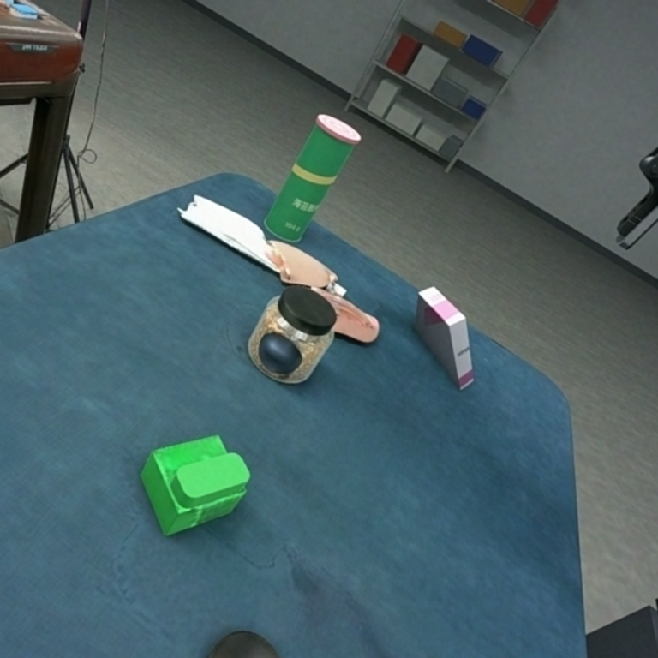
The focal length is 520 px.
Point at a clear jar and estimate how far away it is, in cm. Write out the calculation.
Position in the image: (296, 361)
Opposite edges: (256, 325), (318, 362)
Size in pixels = √((318 − 256)² + (362 − 325)²) = 72 px
True size ≈ 8.0 cm
Depth = focal length × true size ÷ size in pixels = 520 × 8.0 ÷ 72 = 57.8 cm
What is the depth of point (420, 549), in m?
0.49
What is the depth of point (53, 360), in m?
0.47
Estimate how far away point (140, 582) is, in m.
0.36
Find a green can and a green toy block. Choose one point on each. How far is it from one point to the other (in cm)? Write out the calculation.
Green can: pixel (298, 194), depth ≈ 79.1 cm
Green toy block: pixel (195, 491), depth ≈ 37.4 cm
Difference across the image ≈ 33.9 cm
Depth difference = 79.1 − 37.4 = 41.7 cm
Distance = √(difference across the image² + depth difference²) = √(33.9² + 41.7²) = 53.7 cm
